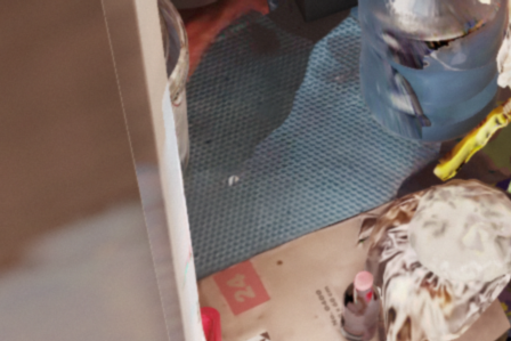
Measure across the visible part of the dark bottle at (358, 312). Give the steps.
True size ≈ 6.3 cm
Edge pixels: (342, 311), (378, 315)
Size in pixels = sqrt((378 - 342)^2 + (315 - 311)^2) = 36 px
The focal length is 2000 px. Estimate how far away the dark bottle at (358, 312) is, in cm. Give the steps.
Depth = focal length * true size / size in pixels = 2000 * 6.3 / 36 = 350.0 cm
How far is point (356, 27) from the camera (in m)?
3.874
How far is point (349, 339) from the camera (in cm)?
349.1
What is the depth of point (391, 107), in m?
3.646
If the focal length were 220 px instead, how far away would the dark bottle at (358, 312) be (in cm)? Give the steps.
Depth = focal length * true size / size in pixels = 220 * 6.3 / 36 = 38.5 cm
